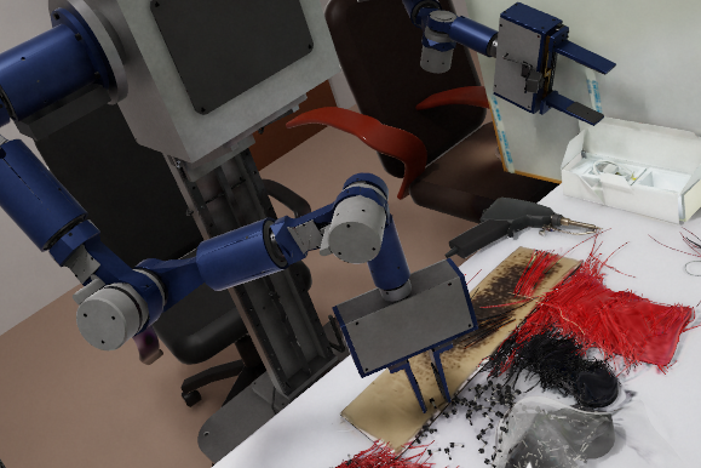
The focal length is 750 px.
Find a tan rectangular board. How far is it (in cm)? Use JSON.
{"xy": [511, 272], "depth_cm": 114.5}
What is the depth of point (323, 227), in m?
0.80
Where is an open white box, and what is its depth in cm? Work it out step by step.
Location: (649, 180)
Edge pixels: (625, 209), (647, 123)
Apparent size = √((647 − 625)² + (209 − 123)²) = 89 px
True size ≈ 13.7 cm
Depth = focal length × true size ÷ apparent size = 750 × 13.7 ÷ 89 = 115.4 cm
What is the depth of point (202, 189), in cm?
136.9
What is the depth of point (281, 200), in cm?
190.5
